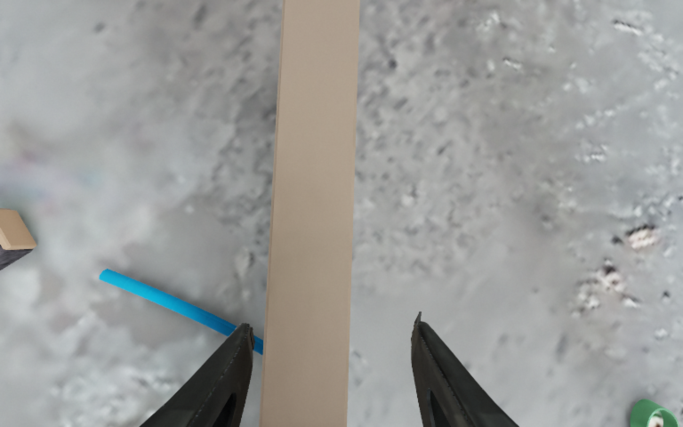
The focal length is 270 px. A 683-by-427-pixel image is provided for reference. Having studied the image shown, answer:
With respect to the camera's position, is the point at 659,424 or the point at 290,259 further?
the point at 659,424

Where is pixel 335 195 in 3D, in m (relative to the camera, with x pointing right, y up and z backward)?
(-0.001, 0.004, -0.066)

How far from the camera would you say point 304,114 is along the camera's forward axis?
67 mm

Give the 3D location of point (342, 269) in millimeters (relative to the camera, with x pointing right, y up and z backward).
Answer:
(0, -13, -64)

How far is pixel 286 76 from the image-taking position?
2.64 inches

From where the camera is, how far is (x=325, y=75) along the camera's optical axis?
0.222 feet

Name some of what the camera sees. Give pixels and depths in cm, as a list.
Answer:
- light brown wooden board (309, 286): 6.3 cm

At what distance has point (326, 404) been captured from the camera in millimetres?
62

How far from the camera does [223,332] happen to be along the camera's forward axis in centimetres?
21.1

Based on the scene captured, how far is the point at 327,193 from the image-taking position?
0.215 ft

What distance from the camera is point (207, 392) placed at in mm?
64

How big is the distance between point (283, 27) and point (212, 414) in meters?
0.10

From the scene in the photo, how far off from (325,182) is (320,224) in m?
0.01

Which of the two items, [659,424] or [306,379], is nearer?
[306,379]

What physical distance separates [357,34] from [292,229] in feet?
0.17

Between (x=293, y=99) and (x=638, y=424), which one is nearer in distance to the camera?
(x=293, y=99)

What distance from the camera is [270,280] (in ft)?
0.21
